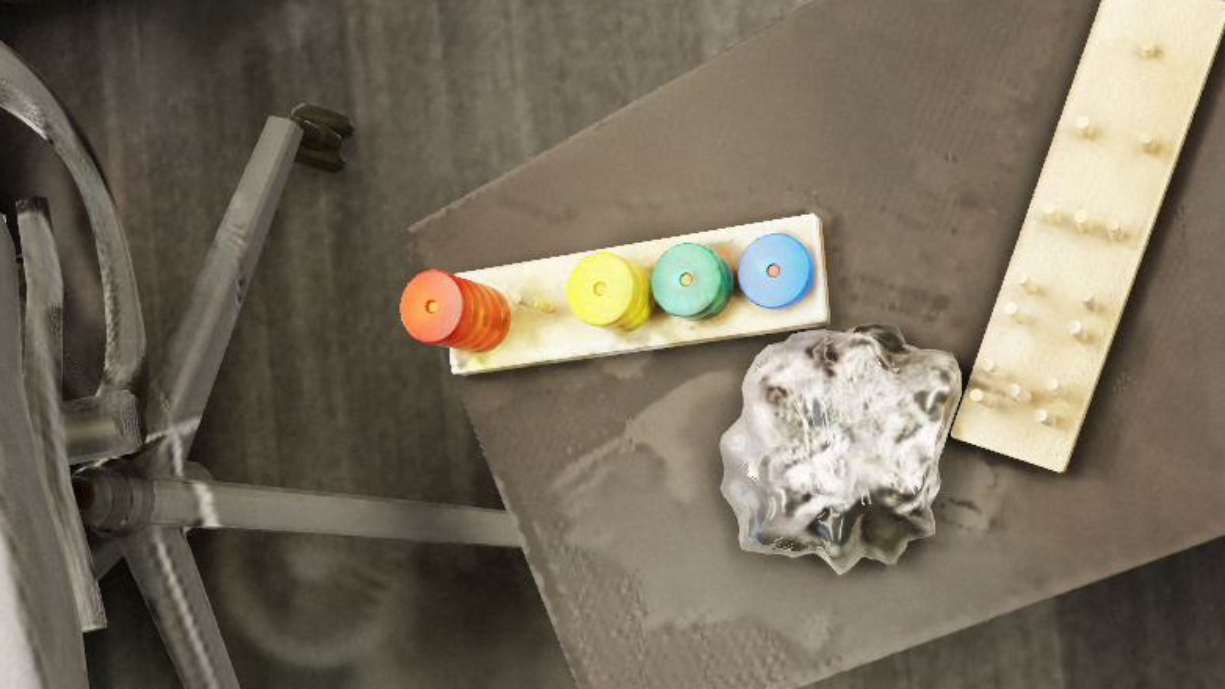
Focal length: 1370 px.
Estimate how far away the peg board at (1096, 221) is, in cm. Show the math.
True span ≈ 5.4 cm
Edge pixels: (1032, 199), (1148, 239)
Span in the image = √((1148 − 1032)² + (239 − 199)²) = 123 px
Distance = focal length × true span ÷ span in the image = 1370 × 5.4 ÷ 123 = 60.1 cm
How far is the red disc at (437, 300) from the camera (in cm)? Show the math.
True span ≈ 3.6 cm
Edge pixels: (437, 270), (437, 344)
Span in the image = 344 − 270 = 74 px
Distance = focal length × true span ÷ span in the image = 1370 × 3.6 ÷ 74 = 66.6 cm
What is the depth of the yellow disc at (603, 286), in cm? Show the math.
True span ≈ 3.7 cm
Edge pixels: (603, 252), (603, 328)
Span in the image = 328 − 252 = 76 px
Distance = focal length × true span ÷ span in the image = 1370 × 3.7 ÷ 76 = 66.7 cm
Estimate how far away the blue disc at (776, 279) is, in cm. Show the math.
True span ≈ 3.7 cm
Edge pixels: (776, 233), (776, 310)
Span in the image = 310 − 233 = 77 px
Distance = focal length × true span ÷ span in the image = 1370 × 3.7 ÷ 77 = 65.8 cm
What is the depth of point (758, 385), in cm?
64.5
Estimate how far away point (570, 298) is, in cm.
67.5
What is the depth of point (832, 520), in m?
0.638
